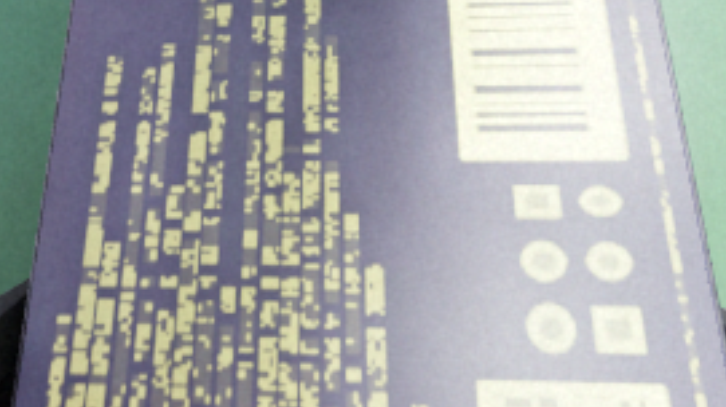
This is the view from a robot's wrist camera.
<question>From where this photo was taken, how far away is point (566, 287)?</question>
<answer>92 millimeters</answer>
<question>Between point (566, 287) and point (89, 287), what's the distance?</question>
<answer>63 millimeters</answer>
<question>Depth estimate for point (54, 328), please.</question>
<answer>89 millimeters</answer>
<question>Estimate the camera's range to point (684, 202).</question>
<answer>94 millimeters</answer>
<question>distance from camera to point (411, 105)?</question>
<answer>96 millimeters</answer>
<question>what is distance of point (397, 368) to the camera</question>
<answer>89 millimeters</answer>
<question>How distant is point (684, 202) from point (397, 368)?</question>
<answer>44 millimeters</answer>
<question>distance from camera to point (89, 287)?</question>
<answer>90 millimeters</answer>
